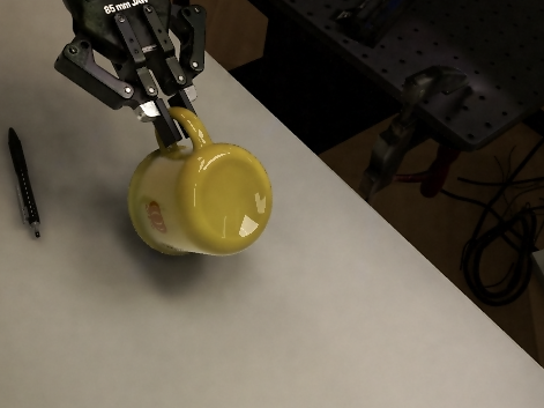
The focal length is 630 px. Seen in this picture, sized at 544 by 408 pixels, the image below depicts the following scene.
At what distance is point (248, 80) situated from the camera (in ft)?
3.652

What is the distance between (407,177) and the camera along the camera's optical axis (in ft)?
2.224

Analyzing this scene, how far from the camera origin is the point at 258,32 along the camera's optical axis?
6.608ft

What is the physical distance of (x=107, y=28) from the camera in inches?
18.80

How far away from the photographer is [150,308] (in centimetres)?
52.0

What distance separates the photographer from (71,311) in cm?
50.8

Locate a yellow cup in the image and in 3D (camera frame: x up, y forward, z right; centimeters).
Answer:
[178, 194], at (0.7, 46.6, -6.9)

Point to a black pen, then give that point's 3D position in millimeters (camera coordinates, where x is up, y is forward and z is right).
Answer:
(27, 212), at (-7, 553, -217)

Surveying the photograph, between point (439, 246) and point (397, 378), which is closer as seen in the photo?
point (397, 378)

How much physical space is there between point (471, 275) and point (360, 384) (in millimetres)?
1082

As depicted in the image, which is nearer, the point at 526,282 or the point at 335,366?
the point at 335,366

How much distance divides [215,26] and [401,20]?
1334 millimetres

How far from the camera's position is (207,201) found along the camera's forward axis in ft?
1.553

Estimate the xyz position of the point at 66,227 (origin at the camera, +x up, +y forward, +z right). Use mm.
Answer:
(-21, 560, -184)

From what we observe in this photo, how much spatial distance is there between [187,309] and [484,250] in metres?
1.196

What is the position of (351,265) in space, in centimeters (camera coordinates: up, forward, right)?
(-5.6, 57.8, 7.3)

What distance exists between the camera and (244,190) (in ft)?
1.622

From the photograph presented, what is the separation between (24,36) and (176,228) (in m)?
0.385

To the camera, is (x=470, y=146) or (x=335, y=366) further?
(x=470, y=146)
